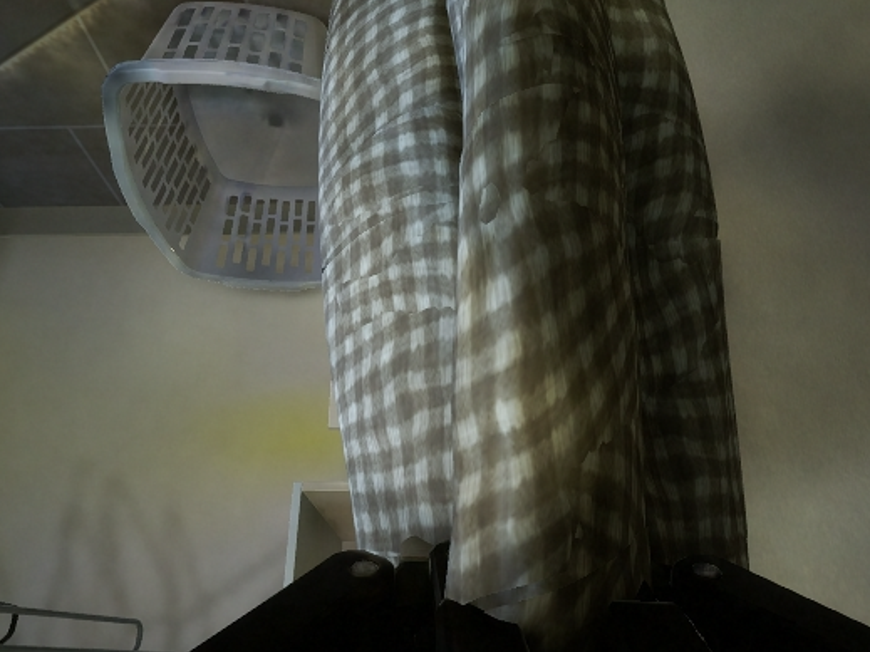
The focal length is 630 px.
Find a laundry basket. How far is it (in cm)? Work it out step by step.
Position in the image: (258, 118)
Opposite edges: (208, 281), (216, 1)
Apparent size = sqrt((216 - 208)^2 + (281 - 1)^2) = 280 px
True size ≈ 56.3 cm
Distance = focal length * true size / apparent size = 630 * 56.3 / 280 = 126.7 cm
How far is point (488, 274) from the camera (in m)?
0.103
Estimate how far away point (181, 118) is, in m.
1.284
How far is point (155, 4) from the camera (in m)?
1.094
